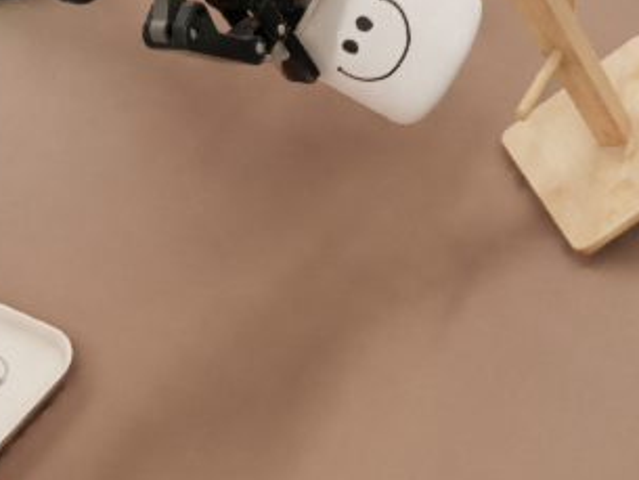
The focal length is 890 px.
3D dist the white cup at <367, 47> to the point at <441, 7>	1.8 in
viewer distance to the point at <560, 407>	23.8 in
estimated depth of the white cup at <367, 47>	18.7 in
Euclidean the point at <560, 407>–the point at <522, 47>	18.3 in
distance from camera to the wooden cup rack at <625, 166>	27.9 in
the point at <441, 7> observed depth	18.7 in
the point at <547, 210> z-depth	28.9 in
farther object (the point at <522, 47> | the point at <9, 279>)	the point at <522, 47>
